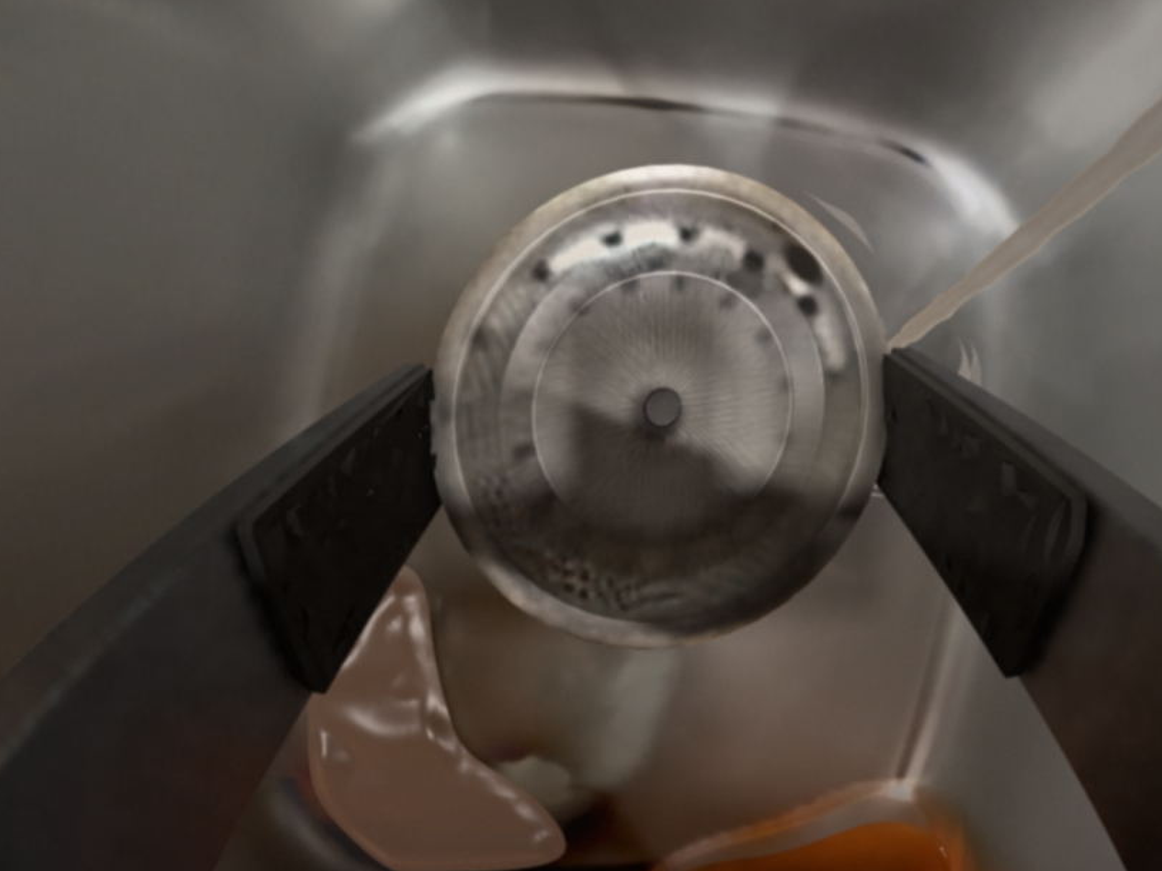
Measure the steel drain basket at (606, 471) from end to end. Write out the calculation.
Physical size ≈ 7.3 cm
Edges: (430, 403), (883, 410)
Apparent size = √((883 − 430)² + (410 − 403)²) = 453 px
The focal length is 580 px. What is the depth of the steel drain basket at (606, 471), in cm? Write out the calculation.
Distance = focal length × physical size / apparent size = 580 × 7.3 / 453 = 9.3 cm
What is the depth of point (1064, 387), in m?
0.191
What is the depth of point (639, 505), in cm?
9.8
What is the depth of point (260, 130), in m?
0.185
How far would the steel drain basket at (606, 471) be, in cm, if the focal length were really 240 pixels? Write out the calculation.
Distance = focal length × physical size / apparent size = 240 × 7.3 / 453 = 3.9 cm
